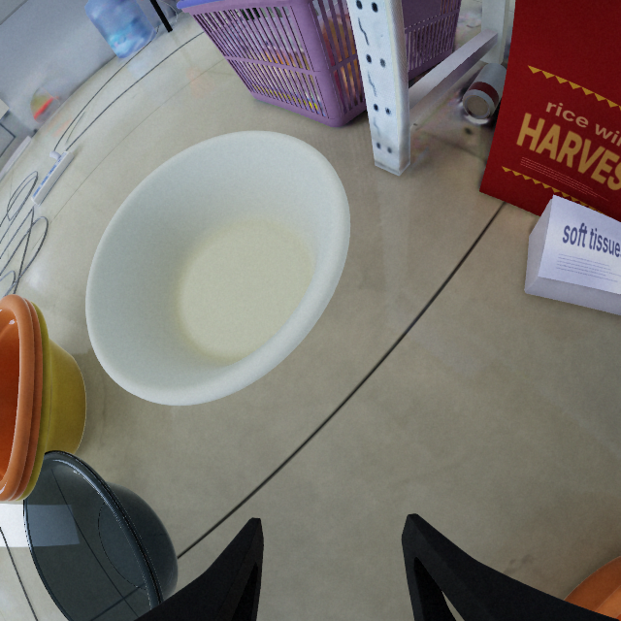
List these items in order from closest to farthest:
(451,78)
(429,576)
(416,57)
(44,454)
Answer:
(429,576) → (44,454) → (451,78) → (416,57)

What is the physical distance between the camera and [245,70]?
428 mm

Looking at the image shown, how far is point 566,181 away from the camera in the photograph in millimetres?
236

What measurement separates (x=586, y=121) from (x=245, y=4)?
15.57 inches

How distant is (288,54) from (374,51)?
0.165 meters

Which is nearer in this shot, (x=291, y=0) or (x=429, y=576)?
(x=429, y=576)

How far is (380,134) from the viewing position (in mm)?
320

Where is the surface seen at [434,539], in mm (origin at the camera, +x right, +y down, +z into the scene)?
(33, 62, 64)

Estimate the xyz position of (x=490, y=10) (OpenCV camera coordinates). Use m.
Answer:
(0.315, -0.526, 0.301)

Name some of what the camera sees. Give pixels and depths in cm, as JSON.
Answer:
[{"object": "yellow basin", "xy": [65, 408], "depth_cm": 31.5}, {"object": "white basin", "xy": [205, 275], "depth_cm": 38.5}, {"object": "white tissue pack", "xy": [565, 247], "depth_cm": 22.9}, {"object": "white metal shelf rack", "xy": [393, 105], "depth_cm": 26.6}, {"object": "grey can", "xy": [491, 87], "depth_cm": 33.1}, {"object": "orange basin", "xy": [39, 359], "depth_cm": 26.4}]

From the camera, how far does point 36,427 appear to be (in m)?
0.236

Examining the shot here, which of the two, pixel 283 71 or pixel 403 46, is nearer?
pixel 403 46

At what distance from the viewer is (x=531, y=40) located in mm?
136

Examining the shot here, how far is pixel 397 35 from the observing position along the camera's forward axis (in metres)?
0.196

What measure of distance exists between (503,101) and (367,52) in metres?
0.135

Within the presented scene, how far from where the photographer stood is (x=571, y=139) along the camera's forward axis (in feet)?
0.627

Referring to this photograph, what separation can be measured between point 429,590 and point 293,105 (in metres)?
0.575

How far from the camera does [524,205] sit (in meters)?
0.305
